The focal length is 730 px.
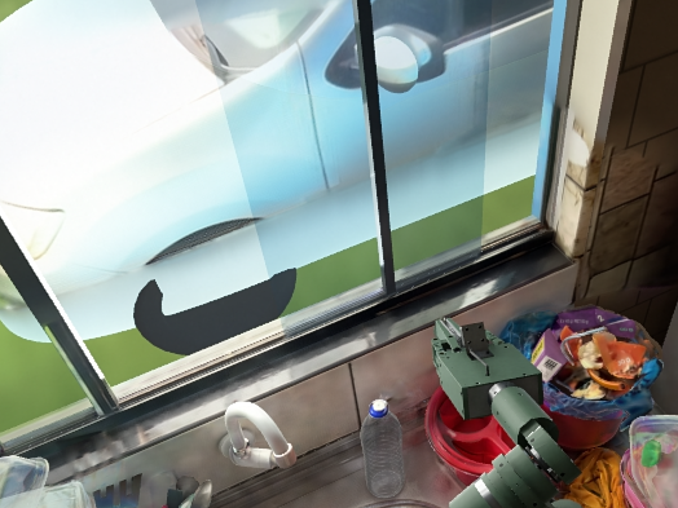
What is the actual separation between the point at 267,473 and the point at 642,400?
23.23 inches

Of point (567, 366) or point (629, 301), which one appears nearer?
point (567, 366)

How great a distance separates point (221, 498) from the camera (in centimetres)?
115.8

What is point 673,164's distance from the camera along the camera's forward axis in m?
1.119

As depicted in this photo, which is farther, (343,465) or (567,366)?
(343,465)

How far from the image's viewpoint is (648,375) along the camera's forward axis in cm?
107.9

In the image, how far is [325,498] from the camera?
1.170 m

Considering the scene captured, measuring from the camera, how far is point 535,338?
3.764ft

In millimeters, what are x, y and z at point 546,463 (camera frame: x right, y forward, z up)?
(187, 654, -190)

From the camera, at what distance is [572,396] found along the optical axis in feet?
3.522

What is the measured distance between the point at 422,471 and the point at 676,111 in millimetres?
665

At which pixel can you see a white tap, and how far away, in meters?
[284,455], 0.850 meters

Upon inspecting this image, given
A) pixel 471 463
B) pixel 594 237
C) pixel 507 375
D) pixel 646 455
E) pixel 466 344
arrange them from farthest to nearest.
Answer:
pixel 594 237 > pixel 471 463 > pixel 646 455 > pixel 466 344 > pixel 507 375

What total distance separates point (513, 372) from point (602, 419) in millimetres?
372

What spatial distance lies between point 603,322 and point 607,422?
0.153 metres

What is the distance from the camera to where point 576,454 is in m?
1.174

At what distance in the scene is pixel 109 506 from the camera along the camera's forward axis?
103.2 cm

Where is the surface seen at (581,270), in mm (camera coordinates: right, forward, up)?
(398, 1204, -29)
